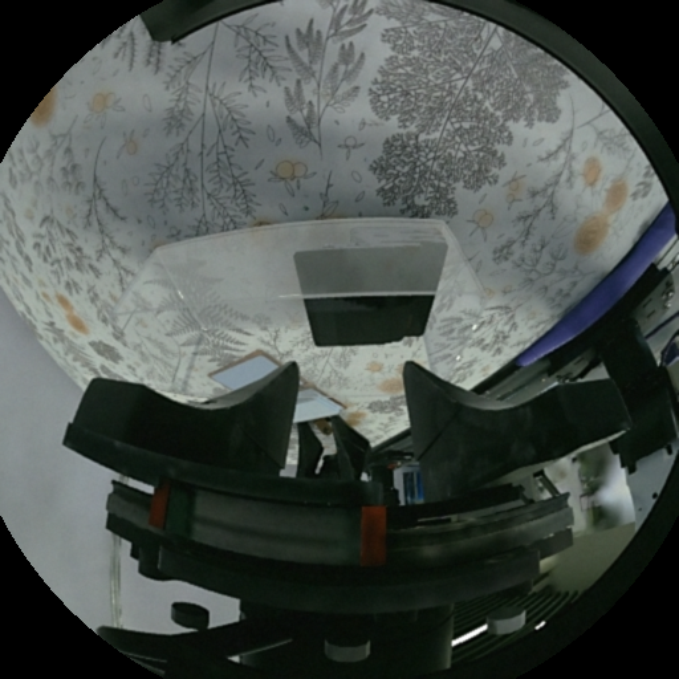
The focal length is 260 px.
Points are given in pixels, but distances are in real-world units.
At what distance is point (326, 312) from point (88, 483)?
0.802 metres

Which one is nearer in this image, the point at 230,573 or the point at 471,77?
the point at 230,573

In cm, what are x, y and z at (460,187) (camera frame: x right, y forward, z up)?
(6.8, 12.0, 8.5)

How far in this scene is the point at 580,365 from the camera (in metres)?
0.222

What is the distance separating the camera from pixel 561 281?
0.166 metres

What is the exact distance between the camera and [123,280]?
16.8cm

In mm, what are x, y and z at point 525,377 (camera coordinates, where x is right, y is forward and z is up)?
(258, 299, -52)

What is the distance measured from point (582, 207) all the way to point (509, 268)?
0.078 m

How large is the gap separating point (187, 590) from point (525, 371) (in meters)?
1.064

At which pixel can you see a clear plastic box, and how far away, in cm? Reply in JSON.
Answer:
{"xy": [216, 325], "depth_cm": 21.4}

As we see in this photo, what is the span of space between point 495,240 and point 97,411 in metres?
0.203

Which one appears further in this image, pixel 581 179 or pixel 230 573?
pixel 581 179

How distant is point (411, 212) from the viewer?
0.136m

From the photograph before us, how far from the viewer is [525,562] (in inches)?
0.68

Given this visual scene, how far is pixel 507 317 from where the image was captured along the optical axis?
0.206 meters

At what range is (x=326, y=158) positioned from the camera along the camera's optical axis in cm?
11.2

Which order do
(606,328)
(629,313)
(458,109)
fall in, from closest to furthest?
(458,109), (629,313), (606,328)

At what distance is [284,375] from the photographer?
122 mm
